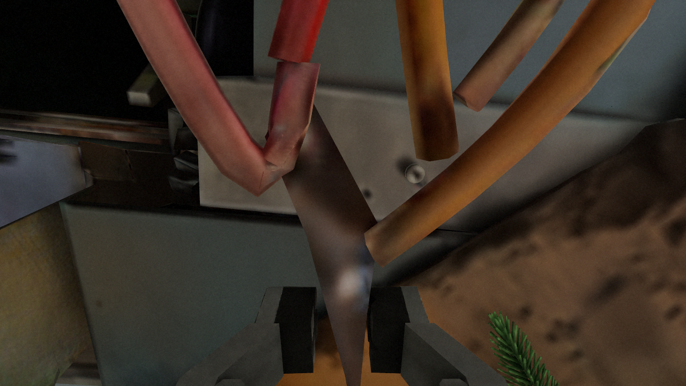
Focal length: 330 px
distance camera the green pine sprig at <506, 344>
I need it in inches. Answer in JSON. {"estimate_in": 6.8}
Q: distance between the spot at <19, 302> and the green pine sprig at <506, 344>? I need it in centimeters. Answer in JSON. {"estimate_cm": 32.8}
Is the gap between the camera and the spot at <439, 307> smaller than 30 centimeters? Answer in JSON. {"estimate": true}
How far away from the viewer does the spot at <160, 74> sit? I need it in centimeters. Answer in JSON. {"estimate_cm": 6.9}
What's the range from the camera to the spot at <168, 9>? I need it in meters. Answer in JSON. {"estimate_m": 0.066}
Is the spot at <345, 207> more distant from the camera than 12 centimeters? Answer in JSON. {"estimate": false}
